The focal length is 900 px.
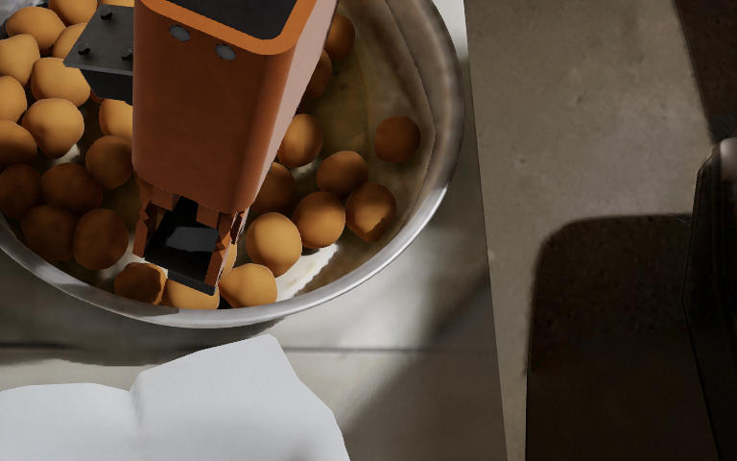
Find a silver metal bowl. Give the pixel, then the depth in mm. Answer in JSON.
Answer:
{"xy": [449, 133], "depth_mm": 475}

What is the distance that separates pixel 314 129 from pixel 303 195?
0.124 feet

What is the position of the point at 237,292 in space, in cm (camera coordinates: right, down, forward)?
(-6.5, 3.1, 44.9)

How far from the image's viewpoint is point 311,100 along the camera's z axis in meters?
0.526

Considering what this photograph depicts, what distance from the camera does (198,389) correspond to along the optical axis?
392 mm

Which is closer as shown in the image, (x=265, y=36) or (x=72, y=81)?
(x=265, y=36)

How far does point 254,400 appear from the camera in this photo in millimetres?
395

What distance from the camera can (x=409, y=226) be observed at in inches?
17.66

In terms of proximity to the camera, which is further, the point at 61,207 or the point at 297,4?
the point at 61,207

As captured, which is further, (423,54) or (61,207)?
(423,54)

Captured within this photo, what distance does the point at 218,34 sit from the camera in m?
0.205

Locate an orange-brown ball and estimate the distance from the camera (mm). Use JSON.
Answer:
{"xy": [43, 222], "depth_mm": 440}

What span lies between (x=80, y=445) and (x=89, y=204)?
0.131 meters

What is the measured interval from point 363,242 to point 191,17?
0.298 meters

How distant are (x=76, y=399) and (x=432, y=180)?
20.4 centimetres

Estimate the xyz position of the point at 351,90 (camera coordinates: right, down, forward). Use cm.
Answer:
(-1.0, -8.3, 53.4)

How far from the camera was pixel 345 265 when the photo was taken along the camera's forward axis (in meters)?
0.488

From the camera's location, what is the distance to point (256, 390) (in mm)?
396

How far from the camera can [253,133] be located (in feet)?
0.771
